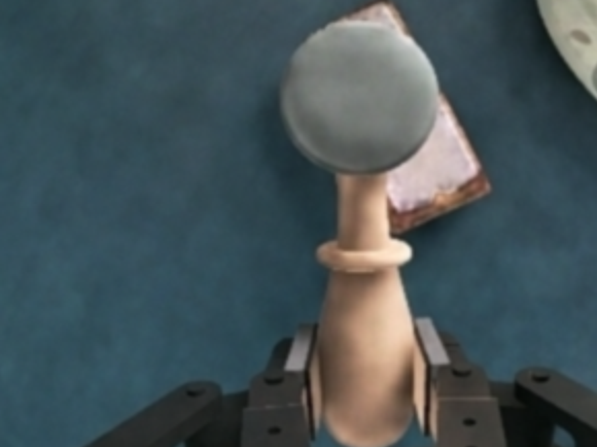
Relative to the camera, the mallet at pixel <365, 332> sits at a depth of 12.7 cm.
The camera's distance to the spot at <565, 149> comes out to 25.7 cm.
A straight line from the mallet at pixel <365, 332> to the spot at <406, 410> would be 3.0 cm long.
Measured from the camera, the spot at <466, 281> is 26.3 cm away.
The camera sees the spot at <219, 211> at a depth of 27.7 cm.
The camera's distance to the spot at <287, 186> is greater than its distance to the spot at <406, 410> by 13.9 cm.
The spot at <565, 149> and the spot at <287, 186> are 16.5 cm apart.
